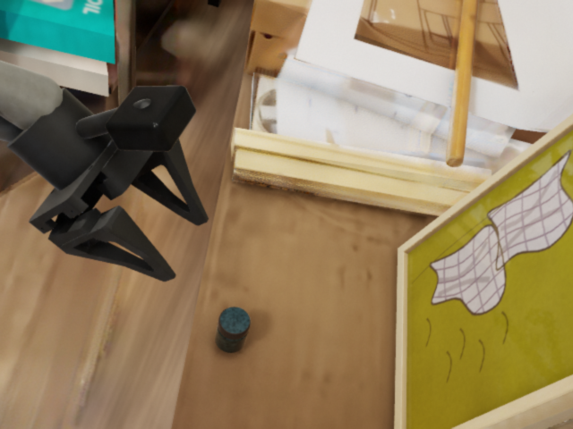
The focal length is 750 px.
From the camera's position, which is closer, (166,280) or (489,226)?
(166,280)

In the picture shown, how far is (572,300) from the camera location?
1.588ft

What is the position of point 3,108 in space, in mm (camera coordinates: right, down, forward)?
(-180, -67, 483)

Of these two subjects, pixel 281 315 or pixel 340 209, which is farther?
pixel 340 209

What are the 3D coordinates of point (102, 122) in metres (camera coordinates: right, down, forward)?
(-0.119, -0.059, 0.491)

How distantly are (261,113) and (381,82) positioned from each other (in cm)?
13.7

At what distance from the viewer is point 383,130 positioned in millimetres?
779

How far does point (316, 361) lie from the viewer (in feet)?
2.067

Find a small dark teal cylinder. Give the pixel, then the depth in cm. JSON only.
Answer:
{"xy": [232, 316], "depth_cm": 60.1}

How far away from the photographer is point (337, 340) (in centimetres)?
64.4

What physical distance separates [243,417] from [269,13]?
387 millimetres

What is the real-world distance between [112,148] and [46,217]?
0.065 meters

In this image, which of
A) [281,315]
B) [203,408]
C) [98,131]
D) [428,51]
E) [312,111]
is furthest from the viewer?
[312,111]

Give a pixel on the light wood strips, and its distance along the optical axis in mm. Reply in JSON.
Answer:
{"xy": [330, 164], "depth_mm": 732}

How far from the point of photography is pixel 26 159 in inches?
20.29

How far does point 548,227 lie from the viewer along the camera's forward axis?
0.533 metres

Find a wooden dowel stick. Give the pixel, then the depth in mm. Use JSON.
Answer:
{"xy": [468, 12], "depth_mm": 744}

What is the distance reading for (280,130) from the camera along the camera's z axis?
75.5cm

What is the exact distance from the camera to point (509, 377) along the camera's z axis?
1.671 feet

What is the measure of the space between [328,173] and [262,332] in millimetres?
173
